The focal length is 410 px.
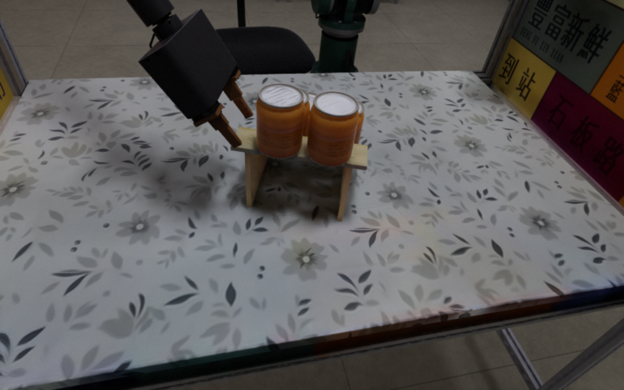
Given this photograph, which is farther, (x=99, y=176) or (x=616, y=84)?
(x=616, y=84)

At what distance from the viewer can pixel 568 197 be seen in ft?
2.55

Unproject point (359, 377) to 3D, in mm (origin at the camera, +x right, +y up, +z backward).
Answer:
(144, -556, -1239)

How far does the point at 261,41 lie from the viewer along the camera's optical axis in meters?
1.76

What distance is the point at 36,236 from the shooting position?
1.960ft

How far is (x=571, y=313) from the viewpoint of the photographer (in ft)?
2.19

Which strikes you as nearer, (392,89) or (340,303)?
(340,303)

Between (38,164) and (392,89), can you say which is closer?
(38,164)

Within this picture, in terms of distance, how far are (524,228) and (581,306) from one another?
5.79 inches

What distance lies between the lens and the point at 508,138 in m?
0.91

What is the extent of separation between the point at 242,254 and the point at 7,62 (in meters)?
0.73

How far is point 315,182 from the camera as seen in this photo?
2.420 feet

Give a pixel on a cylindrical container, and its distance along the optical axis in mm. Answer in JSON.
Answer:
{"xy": [337, 112], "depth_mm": 523}

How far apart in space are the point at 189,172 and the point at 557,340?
1.36m

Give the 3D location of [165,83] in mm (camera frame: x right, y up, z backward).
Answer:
(-175, 133, -485)

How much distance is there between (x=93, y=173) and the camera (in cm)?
70.4

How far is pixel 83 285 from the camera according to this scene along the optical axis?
1.788ft

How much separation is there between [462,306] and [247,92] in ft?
2.13
